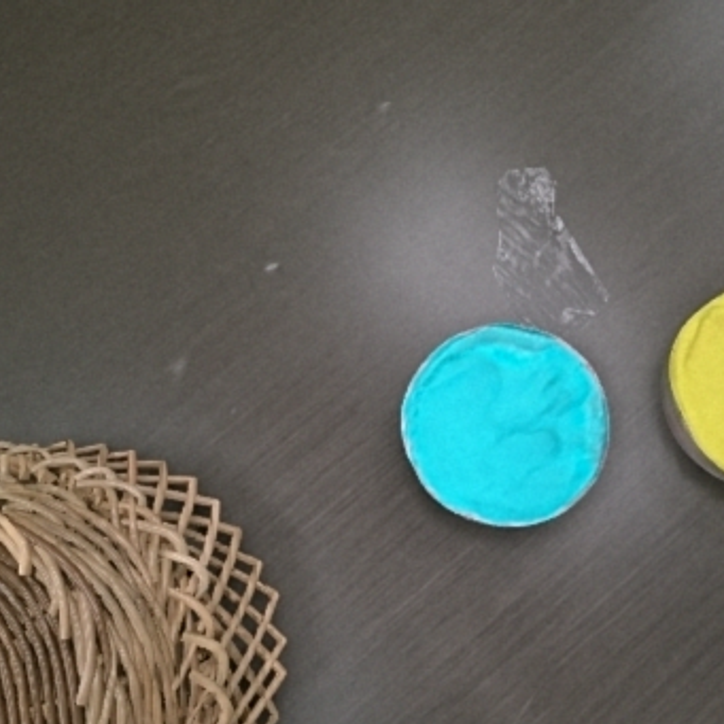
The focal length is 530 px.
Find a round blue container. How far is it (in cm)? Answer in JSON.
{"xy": [500, 393], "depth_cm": 22.9}
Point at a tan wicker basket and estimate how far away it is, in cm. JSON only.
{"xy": [22, 559], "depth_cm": 17.1}
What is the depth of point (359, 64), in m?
0.29
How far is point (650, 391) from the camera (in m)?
0.24
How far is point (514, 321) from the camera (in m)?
0.26
